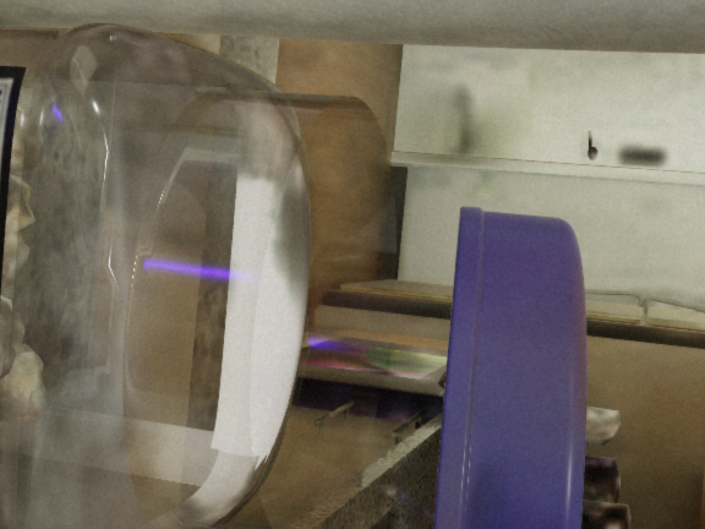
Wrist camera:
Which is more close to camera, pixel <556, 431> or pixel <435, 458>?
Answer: The closer one is pixel <556, 431>.
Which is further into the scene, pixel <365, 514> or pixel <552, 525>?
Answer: I think pixel <365, 514>.
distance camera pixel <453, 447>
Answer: 0.162 m, roughly.
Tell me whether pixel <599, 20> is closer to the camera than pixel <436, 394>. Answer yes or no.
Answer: Yes
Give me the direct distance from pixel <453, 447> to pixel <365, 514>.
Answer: It's about 1.292 m.
